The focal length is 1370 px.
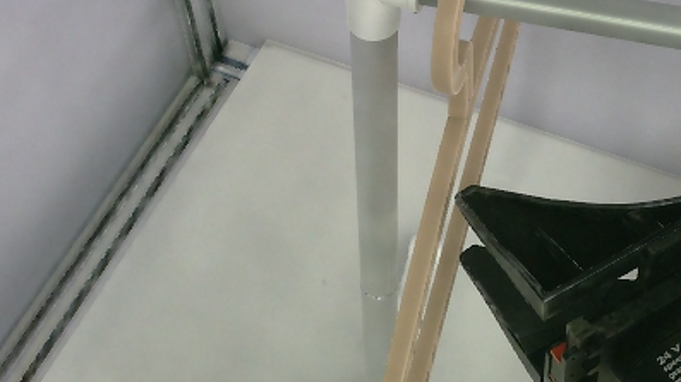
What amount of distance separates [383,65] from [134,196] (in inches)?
24.71

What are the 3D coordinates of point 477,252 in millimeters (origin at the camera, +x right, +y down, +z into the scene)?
(71, 32, 712)

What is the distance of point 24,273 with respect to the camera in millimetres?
1209

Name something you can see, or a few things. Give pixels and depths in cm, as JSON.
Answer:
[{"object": "beige hanger", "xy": [402, 377], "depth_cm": 64.2}]

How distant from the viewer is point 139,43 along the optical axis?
125.7 cm

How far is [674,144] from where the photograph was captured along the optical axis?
116.9 cm

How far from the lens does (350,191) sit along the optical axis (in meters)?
1.217

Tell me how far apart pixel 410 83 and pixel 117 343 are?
0.362m

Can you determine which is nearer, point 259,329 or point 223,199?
point 259,329

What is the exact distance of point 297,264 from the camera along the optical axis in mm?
1179

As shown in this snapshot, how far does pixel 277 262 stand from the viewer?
3.875 ft

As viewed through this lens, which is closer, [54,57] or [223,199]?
[54,57]

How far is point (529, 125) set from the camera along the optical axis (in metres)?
1.243

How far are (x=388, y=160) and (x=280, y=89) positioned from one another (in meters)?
0.561

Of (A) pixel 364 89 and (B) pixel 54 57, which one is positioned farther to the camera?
(B) pixel 54 57

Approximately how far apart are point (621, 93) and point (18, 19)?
49.5 cm

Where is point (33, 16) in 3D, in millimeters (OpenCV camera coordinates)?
(-243, -138, 1084)

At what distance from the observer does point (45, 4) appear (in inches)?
43.07
